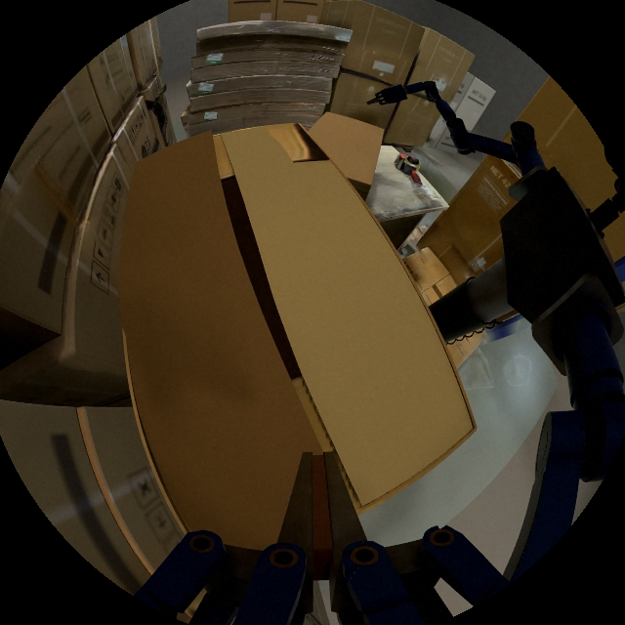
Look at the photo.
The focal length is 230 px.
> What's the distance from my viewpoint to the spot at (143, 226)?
21.4 centimetres
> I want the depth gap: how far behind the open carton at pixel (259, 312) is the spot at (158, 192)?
4.2 centimetres
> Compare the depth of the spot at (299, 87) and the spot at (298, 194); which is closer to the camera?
the spot at (298, 194)
